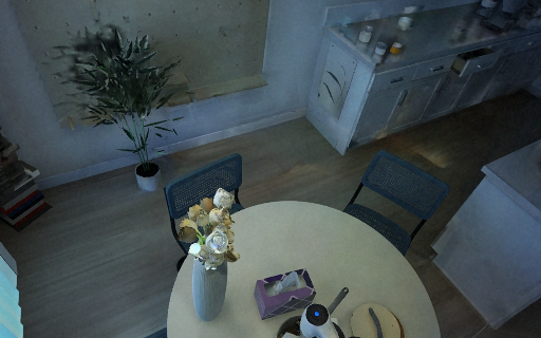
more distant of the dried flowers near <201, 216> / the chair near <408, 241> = chair
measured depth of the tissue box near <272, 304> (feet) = 4.6
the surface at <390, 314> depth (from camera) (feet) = 5.0
